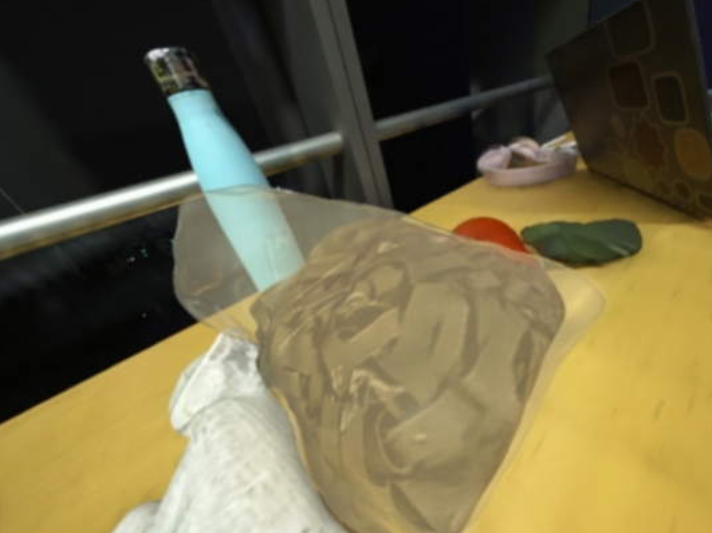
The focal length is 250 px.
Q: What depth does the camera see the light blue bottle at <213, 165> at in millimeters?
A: 264 millimeters
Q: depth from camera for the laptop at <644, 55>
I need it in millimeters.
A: 198 millimeters
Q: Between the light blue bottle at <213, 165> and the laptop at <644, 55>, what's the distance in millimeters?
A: 409 millimeters
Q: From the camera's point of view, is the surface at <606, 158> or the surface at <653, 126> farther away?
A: the surface at <606, 158>
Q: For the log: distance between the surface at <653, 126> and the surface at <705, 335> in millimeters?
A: 225 millimeters
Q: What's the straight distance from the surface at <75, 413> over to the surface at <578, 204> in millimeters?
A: 638 millimeters
